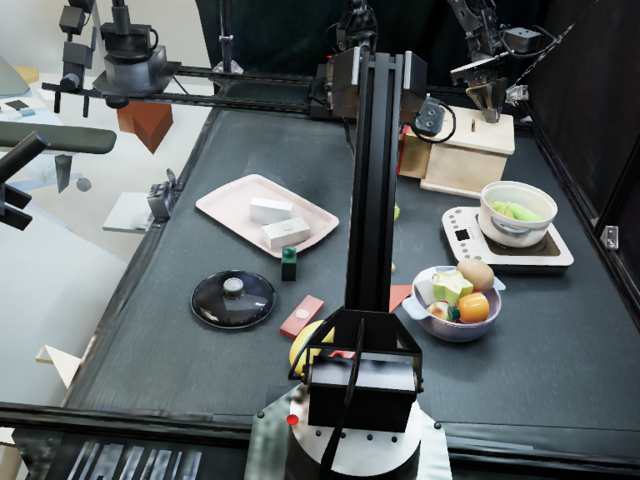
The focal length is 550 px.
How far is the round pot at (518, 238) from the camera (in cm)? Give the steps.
True size ≈ 10.8 cm
Opposite edges: (480, 203), (549, 225)
Size in the image = sqrt((549 - 480)^2 + (225 - 203)^2) = 72 px
Depth = focal length * true size / size in the image = 550 * 10.8 / 72 = 82.5 cm
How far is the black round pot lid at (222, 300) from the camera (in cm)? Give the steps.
True size ≈ 11.8 cm
Opposite edges: (191, 300), (275, 300)
Size in the image = 275 - 191 = 84 px
Depth = focal length * true size / size in the image = 550 * 11.8 / 84 = 77.3 cm
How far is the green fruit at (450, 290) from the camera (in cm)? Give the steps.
True size ≈ 4.5 cm
Opposite edges: (446, 301), (459, 271)
Size in the image = sqrt((459 - 446)^2 + (301 - 271)^2) = 33 px
Depth = focal length * true size / size in the image = 550 * 4.5 / 33 = 75.0 cm
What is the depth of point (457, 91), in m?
1.414
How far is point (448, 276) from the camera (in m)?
0.733
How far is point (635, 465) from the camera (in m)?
0.604
